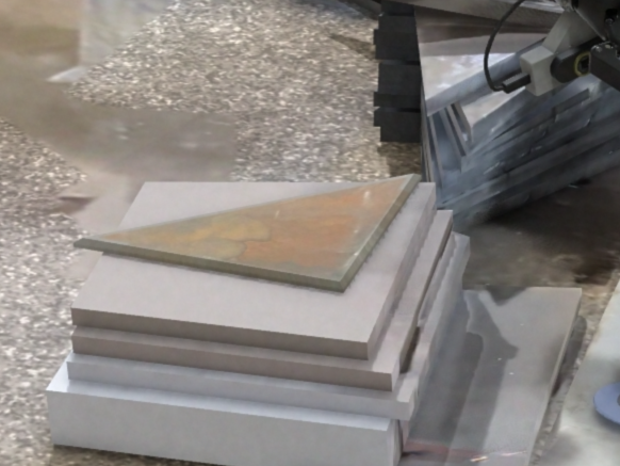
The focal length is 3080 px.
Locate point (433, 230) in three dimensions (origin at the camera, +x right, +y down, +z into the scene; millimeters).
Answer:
(111, -2, 2785)

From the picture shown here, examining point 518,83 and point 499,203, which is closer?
point 518,83

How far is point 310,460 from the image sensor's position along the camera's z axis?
260.0cm

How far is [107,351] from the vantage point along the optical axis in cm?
265.5

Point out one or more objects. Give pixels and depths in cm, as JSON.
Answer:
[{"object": "orange brown triangular plate", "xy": [278, 247], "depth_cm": 271.7}, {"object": "grey plate", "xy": [128, 289], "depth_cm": 268.7}]

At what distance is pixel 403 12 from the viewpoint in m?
3.124

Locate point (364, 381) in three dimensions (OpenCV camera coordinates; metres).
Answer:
(0.046, 0.124, 2.583)

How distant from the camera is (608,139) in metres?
3.114

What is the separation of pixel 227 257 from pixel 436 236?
0.200 meters

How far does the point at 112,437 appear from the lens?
2.657 meters

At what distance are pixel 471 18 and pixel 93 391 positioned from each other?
0.638 meters

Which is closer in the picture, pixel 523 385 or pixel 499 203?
pixel 523 385

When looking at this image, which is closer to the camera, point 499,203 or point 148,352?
point 148,352

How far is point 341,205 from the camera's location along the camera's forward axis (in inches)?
109.46

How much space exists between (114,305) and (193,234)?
0.406ft

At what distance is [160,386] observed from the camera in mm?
2639

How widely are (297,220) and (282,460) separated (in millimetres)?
254

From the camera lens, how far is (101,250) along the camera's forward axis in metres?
2.747
